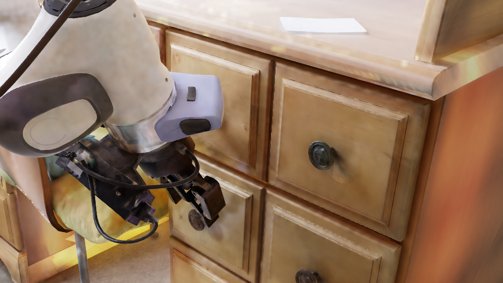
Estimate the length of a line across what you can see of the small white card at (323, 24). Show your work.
Real size ≈ 8.5 cm
Opposite edges: (282, 24), (361, 25)
Apparent size = √((361 - 282)² + (25 - 24)²) = 79 px
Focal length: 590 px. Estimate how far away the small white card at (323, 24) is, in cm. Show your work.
Distance from the camera = focal length · real size / apparent size = 590 · 8.5 / 79 = 63.5 cm
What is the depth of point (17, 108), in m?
0.523
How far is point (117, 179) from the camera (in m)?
0.616
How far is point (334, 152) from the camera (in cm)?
62.1
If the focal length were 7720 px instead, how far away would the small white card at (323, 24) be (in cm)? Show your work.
Distance from the camera = focal length · real size / apparent size = 7720 · 8.5 / 79 = 830.6 cm
